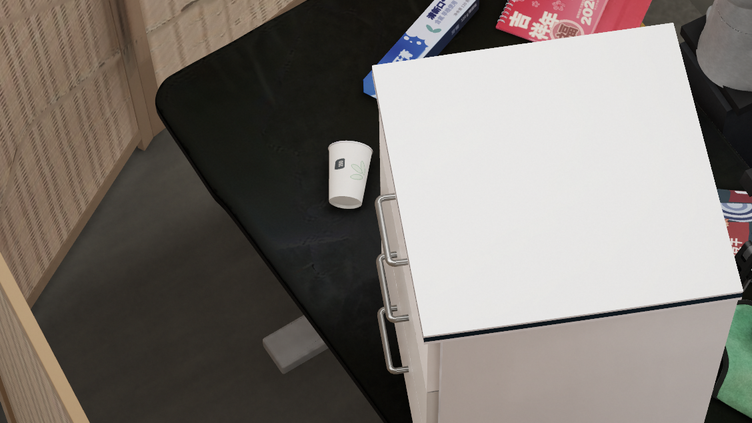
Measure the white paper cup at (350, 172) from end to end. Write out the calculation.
True size ≈ 10.4 cm
Endpoints: (350, 140), (350, 208)
Apparent size = 208 − 140 = 68 px
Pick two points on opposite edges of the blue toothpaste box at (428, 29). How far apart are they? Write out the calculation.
True size ≈ 6.2 cm
Endpoints: (416, 19), (445, 45)
Apparent size = √((445 − 416)² + (45 − 19)²) = 39 px
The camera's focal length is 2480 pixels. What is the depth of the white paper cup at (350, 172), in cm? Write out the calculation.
Depth = focal length × true size / apparent size = 2480 × 10.4 / 68 = 379.3 cm
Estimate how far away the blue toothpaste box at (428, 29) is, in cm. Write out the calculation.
Depth = focal length × true size / apparent size = 2480 × 6.2 / 39 = 394.3 cm
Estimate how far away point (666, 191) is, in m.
3.111
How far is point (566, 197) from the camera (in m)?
3.106
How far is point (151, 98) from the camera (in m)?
4.543
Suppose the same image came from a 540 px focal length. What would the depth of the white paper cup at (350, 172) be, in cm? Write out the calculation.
Depth = focal length × true size / apparent size = 540 × 10.4 / 68 = 82.6 cm
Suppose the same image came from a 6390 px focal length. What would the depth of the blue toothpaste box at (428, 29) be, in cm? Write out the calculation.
Depth = focal length × true size / apparent size = 6390 × 6.2 / 39 = 1015.8 cm
